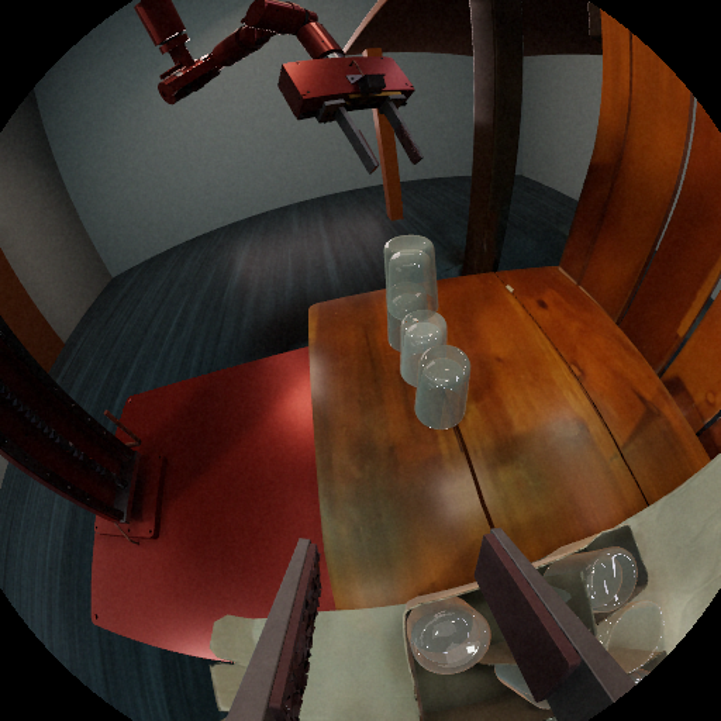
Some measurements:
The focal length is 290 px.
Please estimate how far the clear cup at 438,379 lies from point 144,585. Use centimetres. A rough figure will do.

56cm

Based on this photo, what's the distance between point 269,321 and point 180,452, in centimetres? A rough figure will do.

76cm

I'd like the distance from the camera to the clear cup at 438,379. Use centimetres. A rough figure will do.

21cm

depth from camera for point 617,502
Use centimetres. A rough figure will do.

17cm

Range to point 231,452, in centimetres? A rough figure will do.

46cm

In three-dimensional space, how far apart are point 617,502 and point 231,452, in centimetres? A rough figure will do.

54cm

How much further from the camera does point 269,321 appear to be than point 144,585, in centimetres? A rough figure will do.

86cm

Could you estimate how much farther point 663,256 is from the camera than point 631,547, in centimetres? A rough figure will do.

9cm

